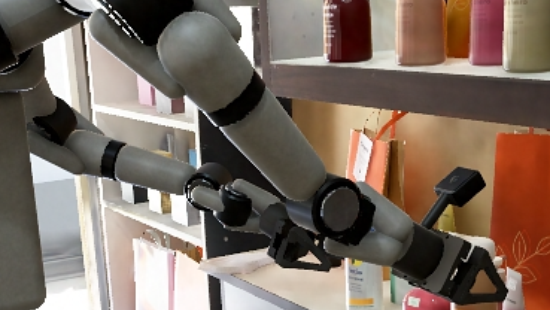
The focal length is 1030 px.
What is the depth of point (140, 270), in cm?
255.3
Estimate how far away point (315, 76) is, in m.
1.473
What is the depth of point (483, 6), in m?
1.256
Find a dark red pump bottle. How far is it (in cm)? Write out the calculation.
Position in the image: (348, 6)
Opposite edges: (324, 2), (369, 2)
Span in pixels = 369 - 324 = 45 px
Actual span: about 6.2 cm
Depth = focal length * actual span / span in pixels = 1030 * 6.2 / 45 = 141.9 cm
